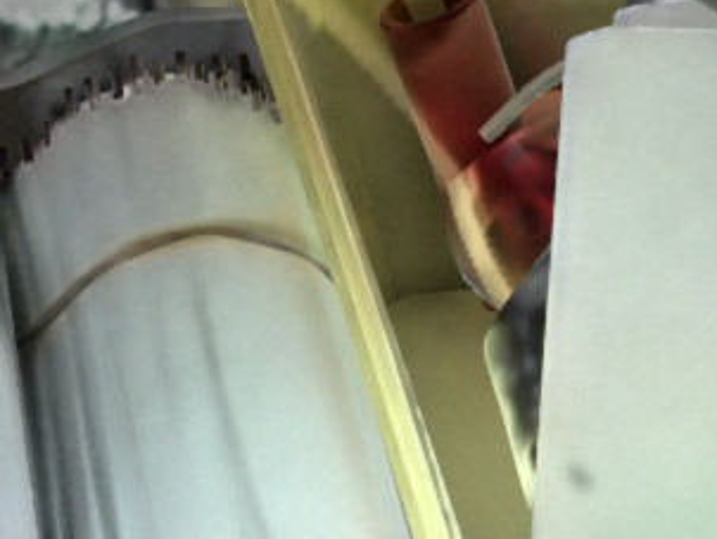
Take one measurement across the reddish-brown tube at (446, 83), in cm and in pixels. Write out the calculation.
Actual size ≈ 1.6 cm
Opposite edges: (406, 98), (505, 62)
Size in the image = √((505 − 406)² + (98 − 62)²) = 105 px
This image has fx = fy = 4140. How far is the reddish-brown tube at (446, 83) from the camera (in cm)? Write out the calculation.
Depth = focal length × actual size / size in the image = 4140 × 1.6 / 105 = 63.1 cm
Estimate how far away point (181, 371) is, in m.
0.577
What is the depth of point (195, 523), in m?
0.557
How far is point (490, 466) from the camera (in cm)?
62.7
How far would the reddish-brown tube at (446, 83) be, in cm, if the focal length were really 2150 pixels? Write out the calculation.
Depth = focal length × actual size / size in the image = 2150 × 1.6 / 105 = 32.8 cm
